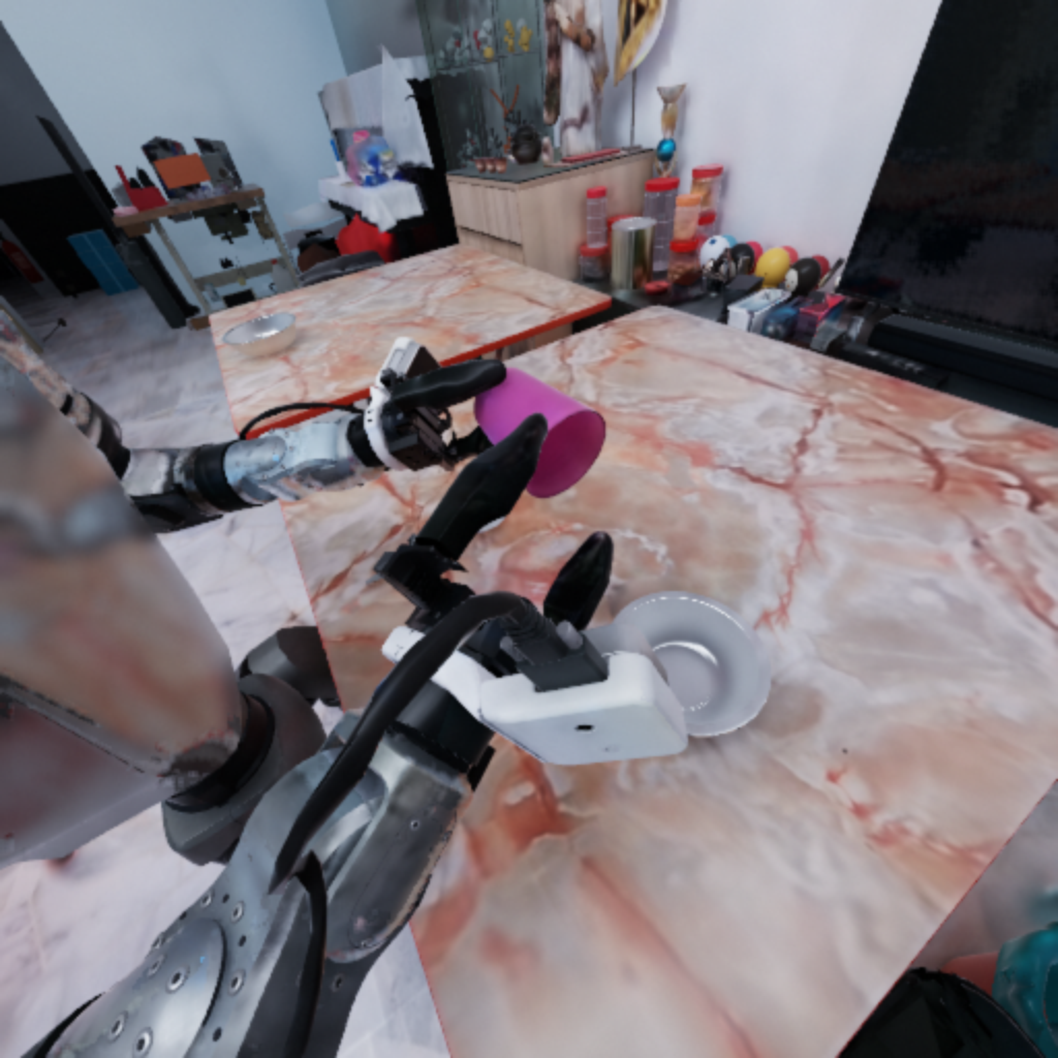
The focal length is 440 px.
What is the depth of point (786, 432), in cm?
61.3
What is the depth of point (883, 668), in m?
0.37
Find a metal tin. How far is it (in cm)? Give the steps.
Position in the image: (639, 255)
Edges: (611, 253), (655, 253)
Apparent size = 655 - 611 = 44 px
Actual size ≈ 14.3 cm
Depth = focal length · actual size / apparent size = 440 · 14.3 / 44 = 143.0 cm
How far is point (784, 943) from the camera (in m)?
0.27
